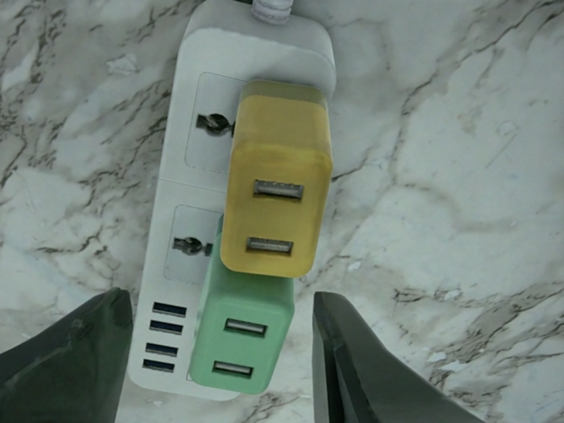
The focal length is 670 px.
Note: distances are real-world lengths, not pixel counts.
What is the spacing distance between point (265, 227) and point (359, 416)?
0.317 ft

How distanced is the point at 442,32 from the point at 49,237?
0.570ft

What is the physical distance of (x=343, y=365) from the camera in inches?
4.10

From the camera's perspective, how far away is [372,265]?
0.932ft

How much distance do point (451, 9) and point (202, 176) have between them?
10.1 centimetres

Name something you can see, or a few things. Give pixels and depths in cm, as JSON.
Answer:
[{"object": "yellow plug", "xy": [297, 154], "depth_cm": 16.8}]

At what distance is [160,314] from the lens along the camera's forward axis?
25.9 cm

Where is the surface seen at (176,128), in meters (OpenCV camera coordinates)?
(-0.034, -0.027, 0.215)

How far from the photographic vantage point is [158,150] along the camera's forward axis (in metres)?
0.255

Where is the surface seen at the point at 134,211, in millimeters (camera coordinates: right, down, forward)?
(-59, 0, 270)

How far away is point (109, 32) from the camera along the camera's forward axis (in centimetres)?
23.0

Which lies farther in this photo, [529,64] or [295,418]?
[295,418]

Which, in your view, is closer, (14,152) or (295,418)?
(14,152)

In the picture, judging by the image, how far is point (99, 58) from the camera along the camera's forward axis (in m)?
0.235

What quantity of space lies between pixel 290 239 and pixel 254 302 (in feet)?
0.082

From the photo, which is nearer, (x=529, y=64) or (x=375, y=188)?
(x=529, y=64)

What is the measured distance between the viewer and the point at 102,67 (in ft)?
0.777

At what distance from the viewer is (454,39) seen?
0.756ft
